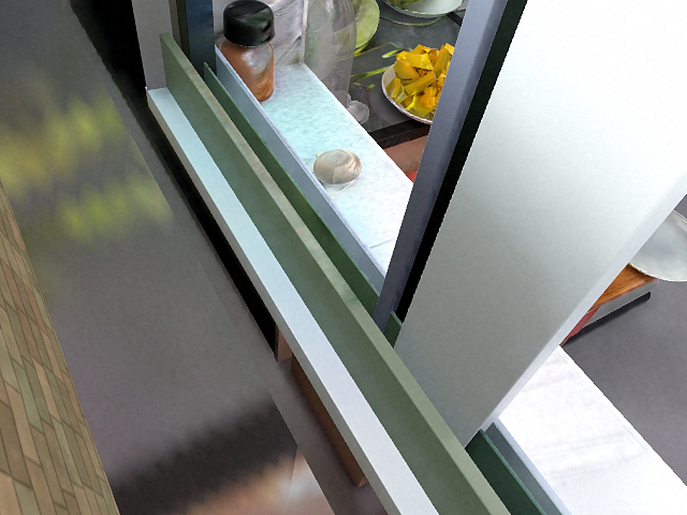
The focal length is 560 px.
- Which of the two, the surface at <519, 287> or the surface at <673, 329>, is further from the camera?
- the surface at <673, 329>
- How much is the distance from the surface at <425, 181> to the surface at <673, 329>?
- ~1719 mm
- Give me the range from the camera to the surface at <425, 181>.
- ~341 mm
